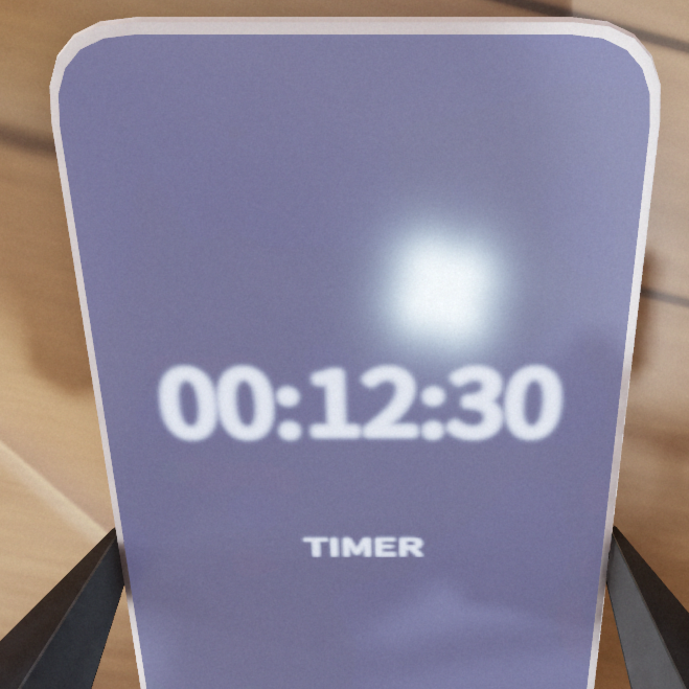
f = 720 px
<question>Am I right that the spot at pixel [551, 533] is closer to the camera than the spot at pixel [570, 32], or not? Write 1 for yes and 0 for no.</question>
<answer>0</answer>
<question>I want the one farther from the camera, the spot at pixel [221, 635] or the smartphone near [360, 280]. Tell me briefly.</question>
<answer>I'd go with the spot at pixel [221, 635].</answer>
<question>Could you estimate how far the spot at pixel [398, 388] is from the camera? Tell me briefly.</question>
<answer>That's 10.0 centimetres.</answer>
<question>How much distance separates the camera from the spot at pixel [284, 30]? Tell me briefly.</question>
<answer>8.4 centimetres or so.</answer>
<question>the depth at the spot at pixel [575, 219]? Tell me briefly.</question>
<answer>Roughly 8.9 centimetres from the viewpoint.</answer>
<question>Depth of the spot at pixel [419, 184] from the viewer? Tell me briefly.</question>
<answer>I'd say 8.9 centimetres.</answer>
